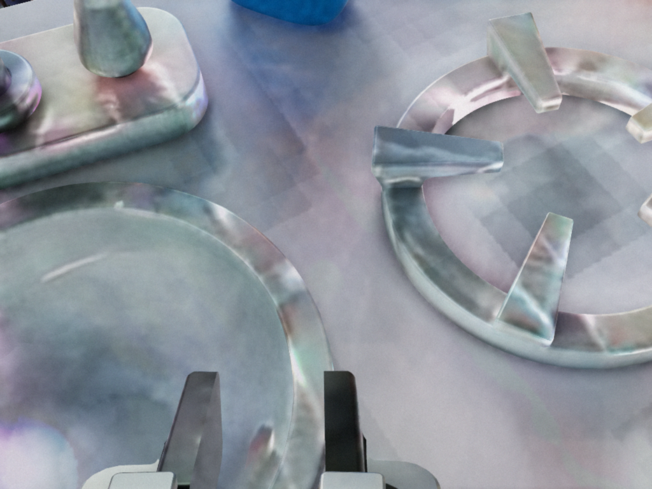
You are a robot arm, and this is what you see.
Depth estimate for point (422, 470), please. 0.132 m.
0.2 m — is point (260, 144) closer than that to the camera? No.
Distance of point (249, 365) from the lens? 0.295 m.
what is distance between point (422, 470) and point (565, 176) 0.186 m.
